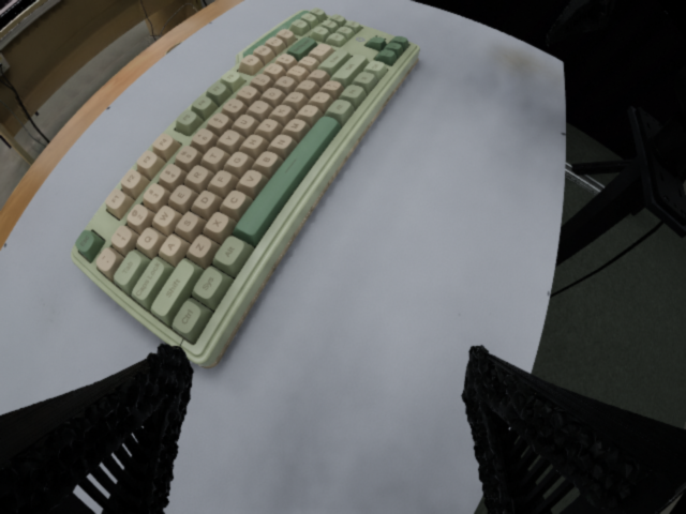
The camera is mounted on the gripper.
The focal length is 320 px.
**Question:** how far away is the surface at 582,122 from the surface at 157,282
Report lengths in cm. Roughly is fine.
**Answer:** 182 cm

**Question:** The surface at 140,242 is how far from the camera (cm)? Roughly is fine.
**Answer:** 19 cm

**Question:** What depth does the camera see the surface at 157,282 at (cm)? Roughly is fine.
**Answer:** 18 cm

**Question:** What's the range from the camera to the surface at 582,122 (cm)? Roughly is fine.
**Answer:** 122 cm

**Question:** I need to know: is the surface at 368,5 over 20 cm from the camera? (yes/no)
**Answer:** yes

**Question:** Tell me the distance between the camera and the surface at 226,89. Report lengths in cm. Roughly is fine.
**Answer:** 24 cm

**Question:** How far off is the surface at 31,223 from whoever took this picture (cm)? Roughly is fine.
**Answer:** 23 cm

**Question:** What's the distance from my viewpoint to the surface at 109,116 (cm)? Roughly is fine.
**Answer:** 28 cm

